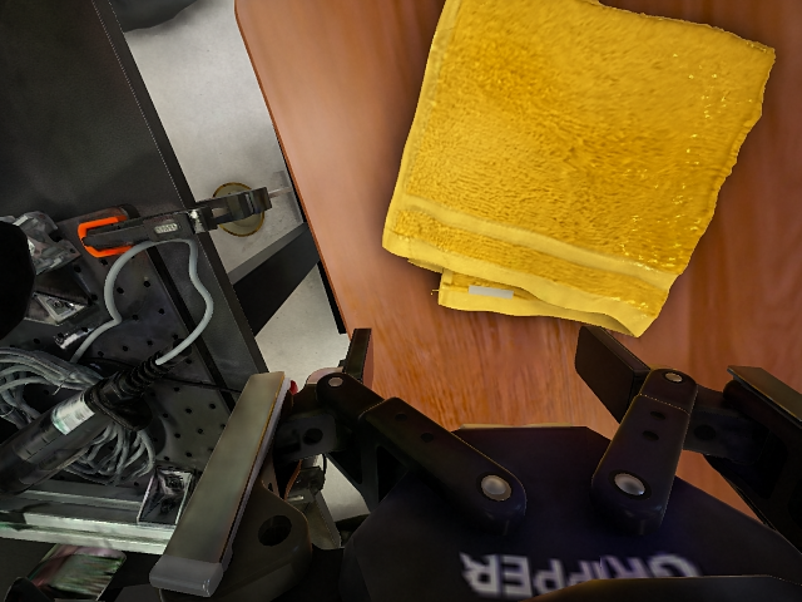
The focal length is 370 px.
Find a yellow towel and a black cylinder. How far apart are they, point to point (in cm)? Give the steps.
Yellow towel: pixel (572, 200), depth ≈ 21.8 cm
Black cylinder: pixel (65, 444), depth ≈ 32.5 cm
Gap in the image plane ≈ 43.8 cm
Depth gap = 32.5 − 21.8 = 10.7 cm
Total distance = √(gap in the image plane² + depth gap²) = √(43.8² + 10.7²) = 45.1 cm
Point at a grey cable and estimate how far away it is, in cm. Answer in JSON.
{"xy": [77, 371], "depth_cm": 31.7}
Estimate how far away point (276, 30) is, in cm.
20.8
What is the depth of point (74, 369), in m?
0.317
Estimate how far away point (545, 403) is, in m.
0.296
